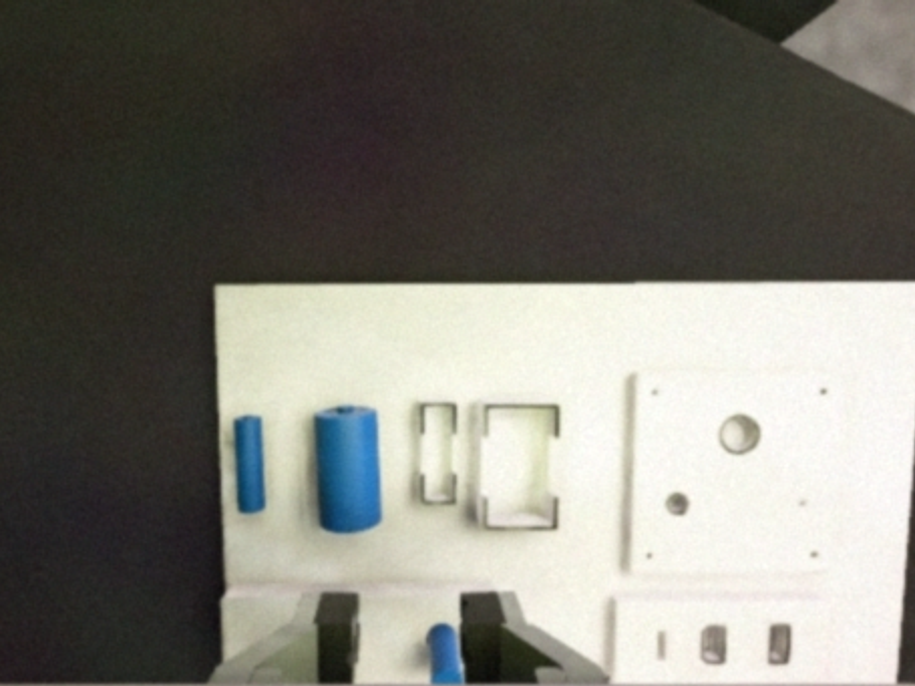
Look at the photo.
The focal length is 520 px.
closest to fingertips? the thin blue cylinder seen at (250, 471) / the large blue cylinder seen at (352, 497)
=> large blue cylinder
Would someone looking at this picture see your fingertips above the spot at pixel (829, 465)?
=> no
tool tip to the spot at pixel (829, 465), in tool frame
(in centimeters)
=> 22.5 right, 0.1 up and 13.7 forward
